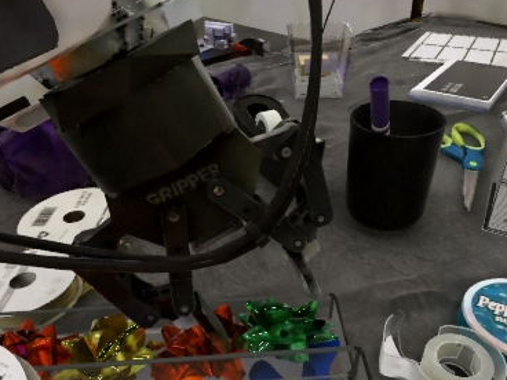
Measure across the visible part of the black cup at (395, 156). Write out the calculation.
Actual size ≈ 12.7 cm
Edges: (390, 232), (399, 100)
Apparent size = √((399 − 390)² + (232 − 100)²) = 132 px
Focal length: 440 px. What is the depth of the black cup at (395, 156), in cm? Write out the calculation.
Distance = focal length × actual size ÷ apparent size = 440 × 12.7 ÷ 132 = 42.3 cm
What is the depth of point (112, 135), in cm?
18.4
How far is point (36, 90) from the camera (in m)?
0.246
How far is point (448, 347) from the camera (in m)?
0.301
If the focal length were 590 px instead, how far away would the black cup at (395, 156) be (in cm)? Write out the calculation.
Distance = focal length × actual size ÷ apparent size = 590 × 12.7 ÷ 132 = 56.8 cm
